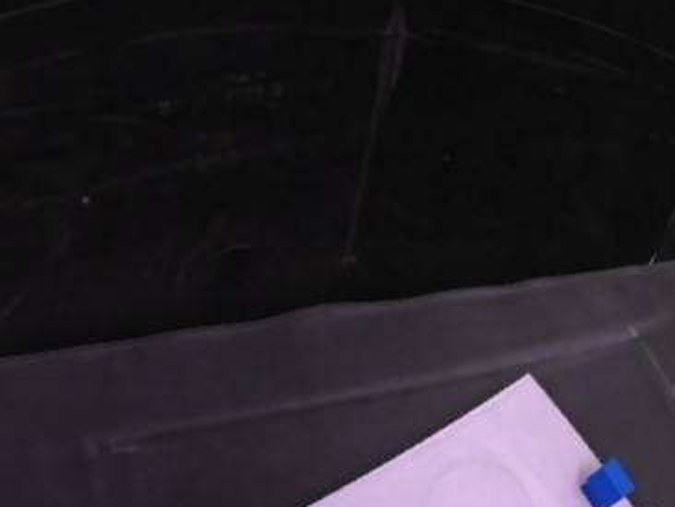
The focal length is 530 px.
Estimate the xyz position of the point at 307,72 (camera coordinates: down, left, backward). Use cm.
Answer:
(-25.0, 3.5, -70.9)

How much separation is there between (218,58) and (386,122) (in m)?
0.316

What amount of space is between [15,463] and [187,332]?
0.394 feet

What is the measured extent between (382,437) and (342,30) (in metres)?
0.582

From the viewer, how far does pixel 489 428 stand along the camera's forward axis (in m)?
0.277

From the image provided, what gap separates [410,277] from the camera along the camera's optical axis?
1124mm

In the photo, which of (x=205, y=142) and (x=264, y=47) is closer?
(x=264, y=47)

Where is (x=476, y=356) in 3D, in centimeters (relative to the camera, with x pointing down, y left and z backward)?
(6.1, -8.7, -31.9)

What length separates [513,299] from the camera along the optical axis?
0.362 meters

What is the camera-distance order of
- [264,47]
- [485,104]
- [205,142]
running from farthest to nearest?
[485,104] → [205,142] → [264,47]

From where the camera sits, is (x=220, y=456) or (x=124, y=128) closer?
(x=220, y=456)

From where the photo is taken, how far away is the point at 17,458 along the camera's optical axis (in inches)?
8.51

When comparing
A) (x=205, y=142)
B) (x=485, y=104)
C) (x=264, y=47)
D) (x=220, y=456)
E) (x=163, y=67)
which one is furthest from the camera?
(x=485, y=104)

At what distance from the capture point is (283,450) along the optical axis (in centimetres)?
25.3

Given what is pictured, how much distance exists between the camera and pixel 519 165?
38.53 inches

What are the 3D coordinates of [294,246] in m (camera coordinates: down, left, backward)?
(-0.013, 0.077, -0.947)

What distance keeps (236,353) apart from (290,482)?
79mm

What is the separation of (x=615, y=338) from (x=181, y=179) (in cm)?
57.6

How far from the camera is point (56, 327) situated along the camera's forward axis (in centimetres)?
76.1

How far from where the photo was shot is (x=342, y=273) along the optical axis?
1.061 m

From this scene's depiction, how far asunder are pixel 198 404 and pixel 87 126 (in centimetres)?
45.9

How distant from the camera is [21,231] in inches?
24.32

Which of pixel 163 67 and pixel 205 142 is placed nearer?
pixel 163 67
